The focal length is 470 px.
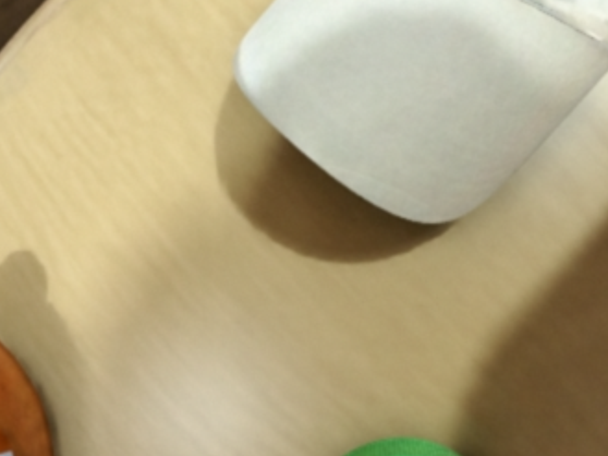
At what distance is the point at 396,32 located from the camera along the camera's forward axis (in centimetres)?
11.7

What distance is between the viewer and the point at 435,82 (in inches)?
4.69

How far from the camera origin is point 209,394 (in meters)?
0.180

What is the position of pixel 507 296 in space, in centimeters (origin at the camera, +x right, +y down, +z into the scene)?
(7.7, 2.7, 16.6)

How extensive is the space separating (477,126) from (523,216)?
59 millimetres

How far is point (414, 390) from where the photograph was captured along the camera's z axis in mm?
169

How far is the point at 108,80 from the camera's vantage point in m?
0.194

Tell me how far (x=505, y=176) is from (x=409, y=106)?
0.052m

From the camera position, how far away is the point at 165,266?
0.606 feet

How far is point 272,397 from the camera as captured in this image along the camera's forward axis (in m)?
0.176

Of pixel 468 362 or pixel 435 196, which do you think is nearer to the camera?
pixel 435 196

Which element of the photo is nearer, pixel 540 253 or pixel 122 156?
pixel 540 253

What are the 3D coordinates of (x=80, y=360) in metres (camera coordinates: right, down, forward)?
(-0.101, 0.059, 0.189)

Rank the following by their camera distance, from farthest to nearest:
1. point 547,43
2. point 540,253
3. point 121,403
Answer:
point 121,403 → point 540,253 → point 547,43

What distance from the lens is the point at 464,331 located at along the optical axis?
16.7 centimetres

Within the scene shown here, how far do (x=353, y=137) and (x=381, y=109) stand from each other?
0.011 metres

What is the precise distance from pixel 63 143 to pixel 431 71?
164 millimetres
